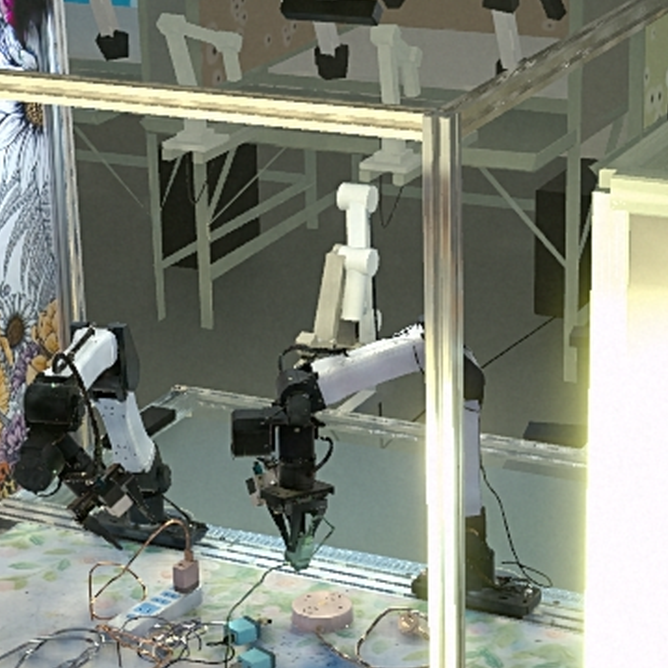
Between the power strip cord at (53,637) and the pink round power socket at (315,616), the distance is 0.41 meters.
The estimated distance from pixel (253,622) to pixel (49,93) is 1.08 meters.
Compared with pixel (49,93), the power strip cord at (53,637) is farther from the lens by 0.78 meters.
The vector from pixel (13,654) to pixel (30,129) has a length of 0.98 meters.
